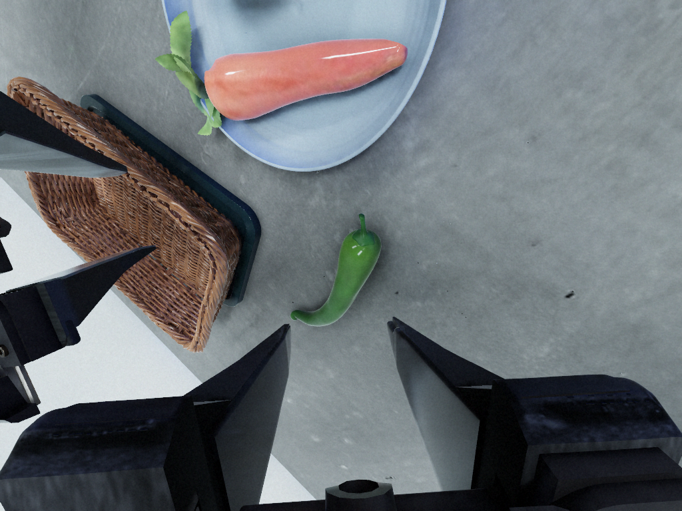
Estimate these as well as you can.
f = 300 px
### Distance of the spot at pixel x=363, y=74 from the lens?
Looks like 16.9 centimetres.

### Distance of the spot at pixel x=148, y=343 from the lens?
Looks like 58.2 centimetres.

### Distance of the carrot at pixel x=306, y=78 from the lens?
Looks like 17.9 centimetres.

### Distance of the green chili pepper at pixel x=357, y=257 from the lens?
Looks like 22.4 centimetres.

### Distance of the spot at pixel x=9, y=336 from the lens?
Looks like 11.6 centimetres.

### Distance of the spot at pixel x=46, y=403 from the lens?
Looks like 46.5 centimetres.

